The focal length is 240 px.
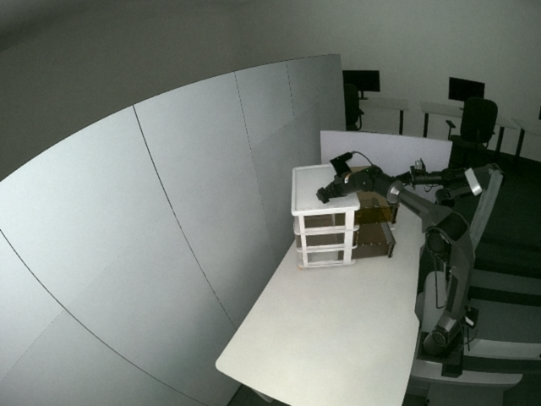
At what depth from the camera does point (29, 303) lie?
0.292m

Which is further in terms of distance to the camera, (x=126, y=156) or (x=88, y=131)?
(x=126, y=156)

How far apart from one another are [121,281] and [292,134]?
0.986 metres

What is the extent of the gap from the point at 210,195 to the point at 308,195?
1.160ft

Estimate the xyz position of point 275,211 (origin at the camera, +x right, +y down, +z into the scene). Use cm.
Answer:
(2.2, 4.2, 116.1)

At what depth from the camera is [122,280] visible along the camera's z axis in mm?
515

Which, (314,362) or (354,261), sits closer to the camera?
(314,362)

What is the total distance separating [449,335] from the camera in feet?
1.390

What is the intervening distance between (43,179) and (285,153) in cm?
99.2

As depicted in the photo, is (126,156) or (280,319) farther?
(280,319)

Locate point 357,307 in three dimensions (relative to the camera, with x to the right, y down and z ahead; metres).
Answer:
(0.309, 0.368, 0.767)

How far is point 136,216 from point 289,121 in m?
0.849

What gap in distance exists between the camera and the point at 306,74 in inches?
48.69

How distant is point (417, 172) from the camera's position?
2.910 ft

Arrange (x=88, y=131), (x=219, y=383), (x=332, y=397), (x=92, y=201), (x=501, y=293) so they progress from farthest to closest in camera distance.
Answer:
(x=219, y=383), (x=501, y=293), (x=332, y=397), (x=92, y=201), (x=88, y=131)

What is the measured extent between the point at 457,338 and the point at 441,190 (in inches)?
25.78

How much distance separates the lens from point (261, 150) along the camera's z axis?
972 mm

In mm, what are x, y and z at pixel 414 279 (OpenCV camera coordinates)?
(560, 297, 800)

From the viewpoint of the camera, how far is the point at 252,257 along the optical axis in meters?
1.046

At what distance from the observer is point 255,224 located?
102.7 cm

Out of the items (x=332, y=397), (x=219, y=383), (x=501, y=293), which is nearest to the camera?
(x=332, y=397)

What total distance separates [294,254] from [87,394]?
946mm

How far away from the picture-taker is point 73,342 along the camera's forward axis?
0.379 metres
